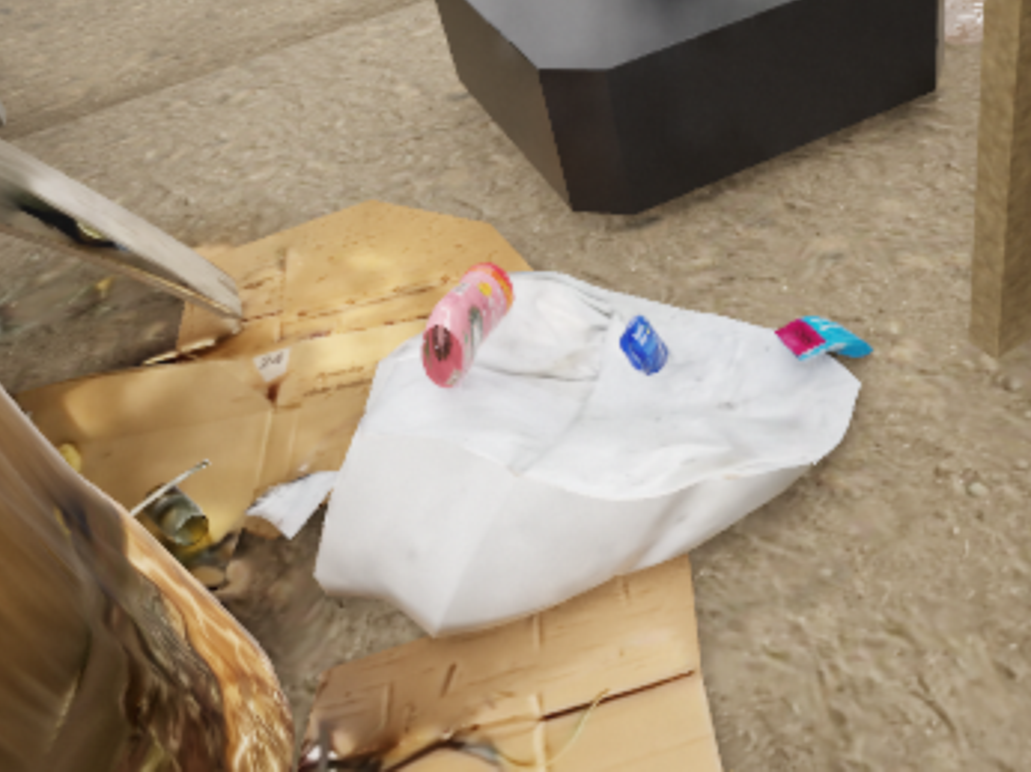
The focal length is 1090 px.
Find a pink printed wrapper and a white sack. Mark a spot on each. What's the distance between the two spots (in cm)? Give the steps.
Pink printed wrapper: at (493, 293), depth ≈ 109.3 cm
White sack: at (567, 463), depth ≈ 94.8 cm
Difference across the image ≈ 17.8 cm
Depth difference = 109.3 - 94.8 = 14.5 cm
Total distance = √(difference across the image² + depth difference²) = √(17.8² + 14.5²) = 23.0 cm
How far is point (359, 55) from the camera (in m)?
2.001
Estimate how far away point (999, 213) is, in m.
1.053
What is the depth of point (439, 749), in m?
0.916
